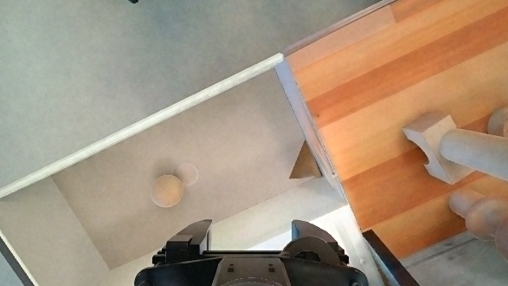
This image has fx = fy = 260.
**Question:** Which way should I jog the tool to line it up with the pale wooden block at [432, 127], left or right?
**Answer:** Right

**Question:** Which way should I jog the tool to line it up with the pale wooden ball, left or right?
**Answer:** Left

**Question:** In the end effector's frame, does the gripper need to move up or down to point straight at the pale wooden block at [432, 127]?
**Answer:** Up

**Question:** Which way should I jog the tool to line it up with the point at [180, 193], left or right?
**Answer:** Left

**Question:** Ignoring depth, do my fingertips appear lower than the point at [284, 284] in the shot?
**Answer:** No

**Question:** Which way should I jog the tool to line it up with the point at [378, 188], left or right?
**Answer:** Right

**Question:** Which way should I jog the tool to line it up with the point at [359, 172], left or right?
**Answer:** Right

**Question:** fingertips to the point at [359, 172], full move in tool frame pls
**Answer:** 11.1 cm to the right, 4.4 cm up, 8.1 cm forward

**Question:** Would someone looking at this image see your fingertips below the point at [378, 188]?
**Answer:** Yes

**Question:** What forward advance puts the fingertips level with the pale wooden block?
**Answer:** 3.8 cm

